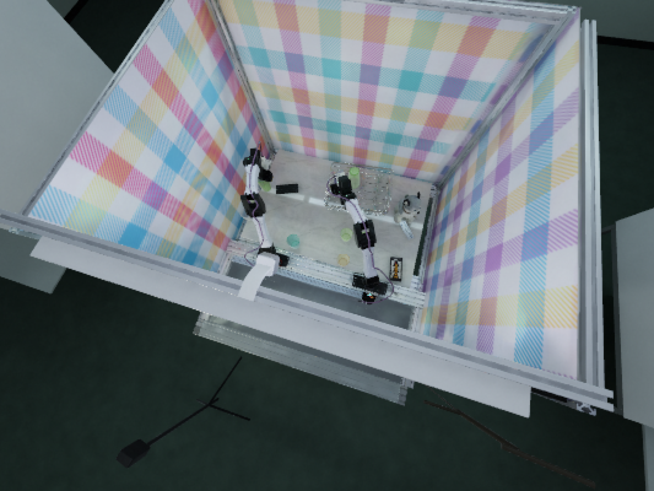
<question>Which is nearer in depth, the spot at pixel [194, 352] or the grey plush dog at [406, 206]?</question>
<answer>the grey plush dog at [406, 206]</answer>
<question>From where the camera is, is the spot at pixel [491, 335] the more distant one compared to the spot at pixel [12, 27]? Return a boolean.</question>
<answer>false</answer>
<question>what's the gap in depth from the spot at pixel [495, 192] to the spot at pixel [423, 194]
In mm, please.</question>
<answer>679 mm</answer>
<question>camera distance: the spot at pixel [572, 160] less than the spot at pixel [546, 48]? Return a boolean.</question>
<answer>true</answer>
